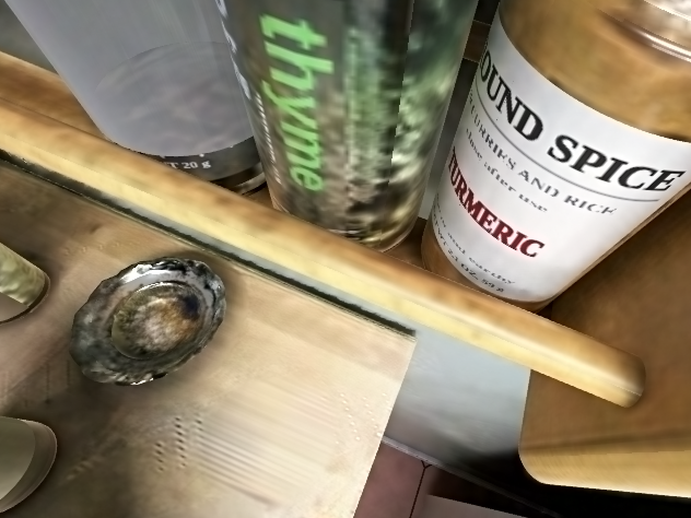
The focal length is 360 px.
Need depth of the round dish near <166, 329> from the camera. Report lengths in mm.

324

The spot at <660, 342> is how far from the camera (mm)?

54

Work out how far the spot at <531, 462> is from the camera's viewpoint. Report lengths in mm.

94

Compute the depth of the spot at <361, 308> in camera coordinates. Report lengths in mm.

338

What's the distance between the round dish near <166, 329> and the spot at <270, 270> (mm)?

85

Which of these is closer to the viewer: the spot at <270, 270> or the spot at <254, 390>?

spot at <254, 390>

In this picture, how far from the camera is the spot at <468, 245> (mm)?

82

How far from the camera would you say the spot at <243, 268> is (mm)?

348

